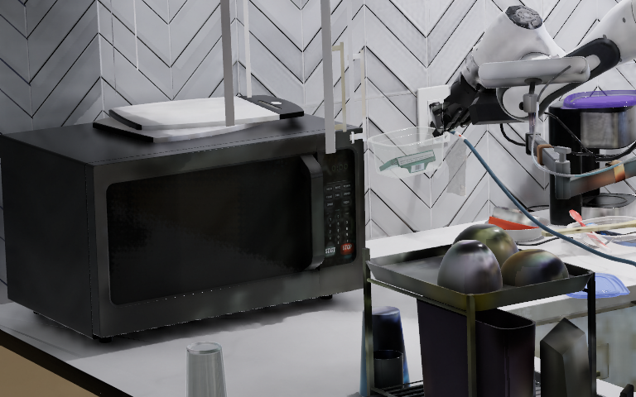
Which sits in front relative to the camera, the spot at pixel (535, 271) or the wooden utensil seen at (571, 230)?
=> The spot at pixel (535, 271)
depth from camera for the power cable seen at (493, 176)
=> Approximately 4.48 metres
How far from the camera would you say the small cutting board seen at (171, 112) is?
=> Approximately 4.14 metres
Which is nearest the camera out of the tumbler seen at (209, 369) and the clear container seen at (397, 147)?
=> The tumbler
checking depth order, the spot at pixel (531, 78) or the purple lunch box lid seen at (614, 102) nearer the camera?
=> The spot at pixel (531, 78)
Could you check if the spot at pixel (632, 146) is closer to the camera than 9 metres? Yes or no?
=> Yes
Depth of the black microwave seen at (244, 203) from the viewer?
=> Approximately 3.95 metres
